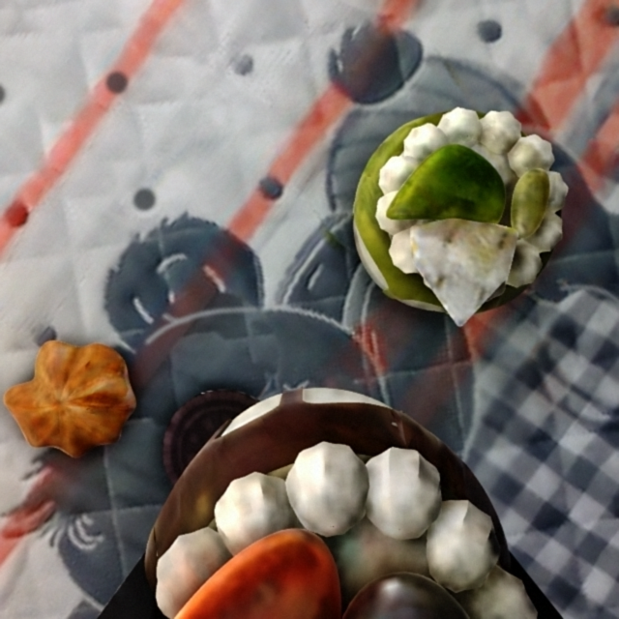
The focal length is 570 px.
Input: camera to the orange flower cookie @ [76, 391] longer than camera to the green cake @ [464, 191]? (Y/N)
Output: Y
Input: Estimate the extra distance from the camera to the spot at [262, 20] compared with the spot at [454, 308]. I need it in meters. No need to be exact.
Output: approx. 0.06 m
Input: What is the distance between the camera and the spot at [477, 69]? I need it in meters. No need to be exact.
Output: approx. 0.22 m
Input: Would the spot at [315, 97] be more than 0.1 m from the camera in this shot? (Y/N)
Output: Y
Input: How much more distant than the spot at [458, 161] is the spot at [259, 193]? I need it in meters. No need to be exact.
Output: approx. 0.05 m
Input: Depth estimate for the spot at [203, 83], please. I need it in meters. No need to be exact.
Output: approx. 0.22 m
